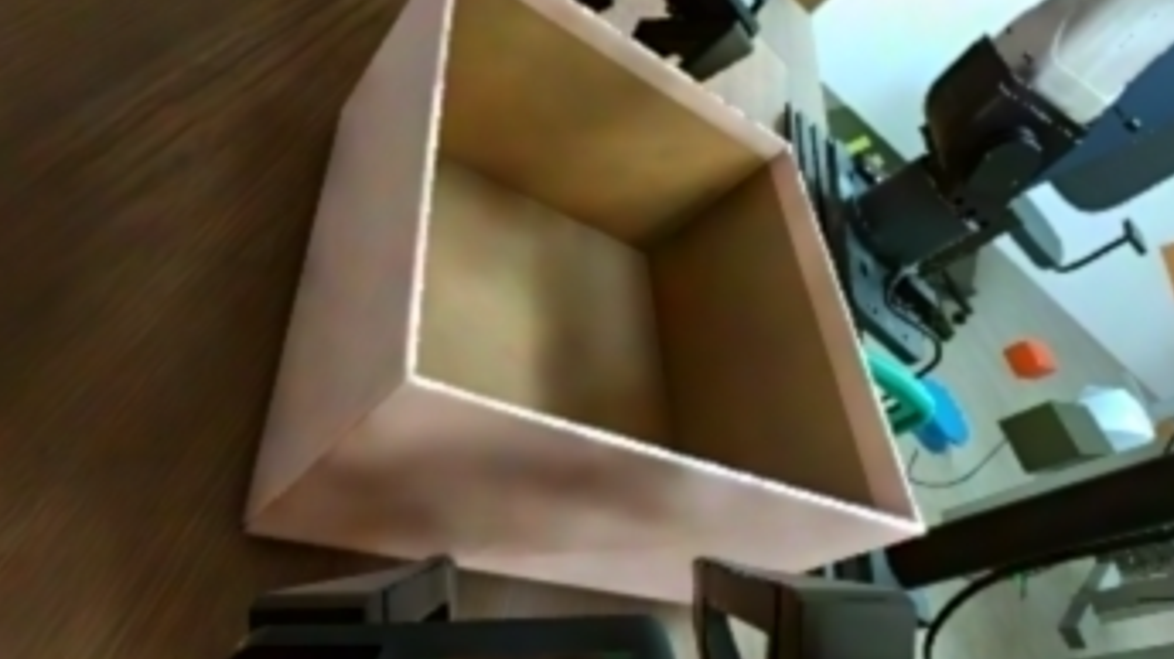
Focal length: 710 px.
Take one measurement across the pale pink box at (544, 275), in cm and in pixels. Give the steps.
Actual size ≈ 20.6 cm
Opposite edges: (314, 220), (862, 353)
Apparent size = sqrt((862 - 314)^2 + (353 - 220)^2) = 564 px
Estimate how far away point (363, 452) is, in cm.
16.1
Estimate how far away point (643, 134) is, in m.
0.33
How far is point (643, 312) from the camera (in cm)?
36.6
